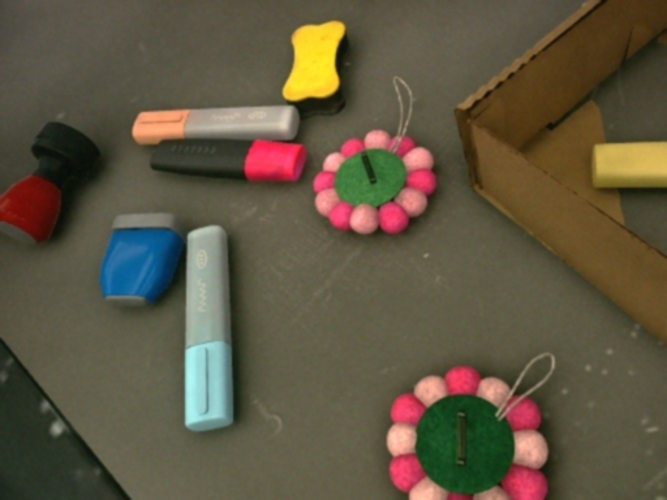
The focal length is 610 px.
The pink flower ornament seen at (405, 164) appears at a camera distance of 35.3 cm.
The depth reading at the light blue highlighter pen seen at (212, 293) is 33.7 cm.
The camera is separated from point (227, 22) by 49.1 cm.
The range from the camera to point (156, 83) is 47.2 cm.
